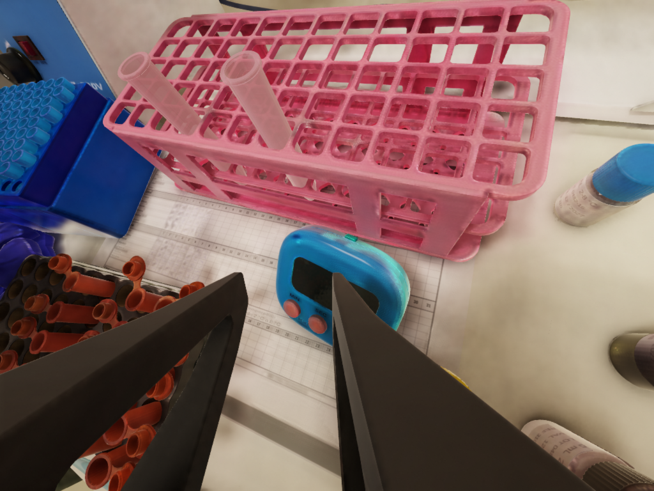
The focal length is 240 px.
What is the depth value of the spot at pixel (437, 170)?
It's roughly 162mm from the lens.
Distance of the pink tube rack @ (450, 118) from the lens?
172mm from the camera.
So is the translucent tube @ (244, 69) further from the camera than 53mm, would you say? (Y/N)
Y
